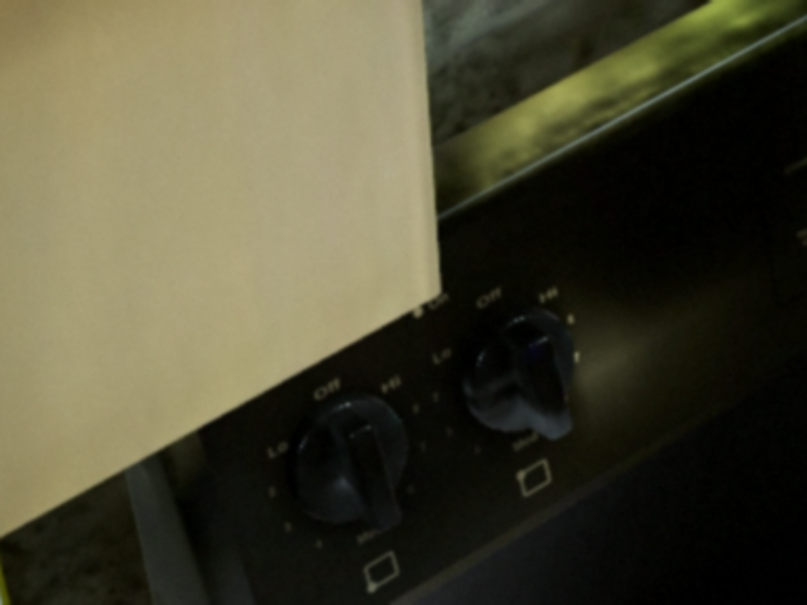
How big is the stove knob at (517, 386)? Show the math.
Real size ≈ 4.7 cm
Edge pixels: (515, 430), (522, 306)
Size in pixels = √((522 - 515)² + (430 - 306)²) = 124 px
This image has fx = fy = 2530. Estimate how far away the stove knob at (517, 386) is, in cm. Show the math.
Depth = focal length · real size / size in pixels = 2530 · 4.7 / 124 = 95.9 cm
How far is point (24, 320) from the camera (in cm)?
45.5
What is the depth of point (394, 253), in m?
0.509
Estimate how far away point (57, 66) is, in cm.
42.6
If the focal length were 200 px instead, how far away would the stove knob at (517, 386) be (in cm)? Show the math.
Depth = focal length · real size / size in pixels = 200 · 4.7 / 124 = 7.6 cm
